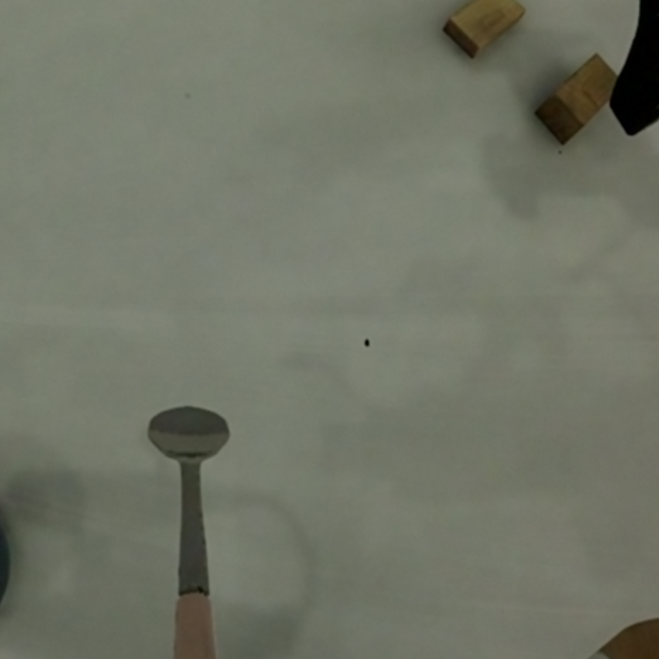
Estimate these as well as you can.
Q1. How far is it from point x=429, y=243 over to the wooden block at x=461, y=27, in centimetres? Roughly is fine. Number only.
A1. 15

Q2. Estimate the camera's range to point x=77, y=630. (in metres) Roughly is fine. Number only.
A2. 0.30

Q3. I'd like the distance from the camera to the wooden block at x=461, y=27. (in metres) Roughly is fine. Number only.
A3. 0.41

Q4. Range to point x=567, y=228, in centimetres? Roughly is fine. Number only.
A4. 41

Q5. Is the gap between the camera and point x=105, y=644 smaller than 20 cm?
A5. no

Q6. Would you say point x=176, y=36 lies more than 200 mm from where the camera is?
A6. yes

